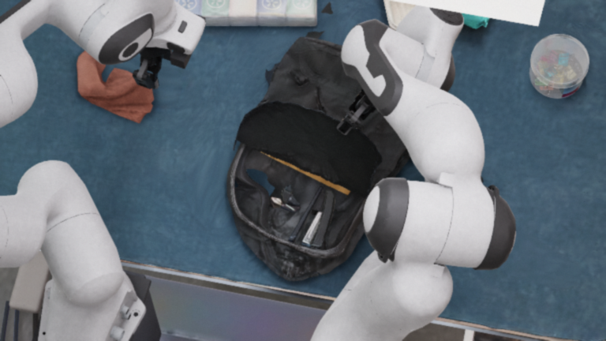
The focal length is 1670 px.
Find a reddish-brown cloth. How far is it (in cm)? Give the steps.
Pixel: (136, 97)
Opposite edges: (77, 72), (152, 107)
Size in the image = √((152 - 77)² + (107 - 72)²) = 83 px
Physical size ≈ 16.1 cm
Depth = focal length · physical size / size in the image = 1670 · 16.1 / 83 = 323.9 cm
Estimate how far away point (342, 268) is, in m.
3.034
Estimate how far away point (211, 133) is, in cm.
314.2
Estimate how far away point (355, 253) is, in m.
3.045
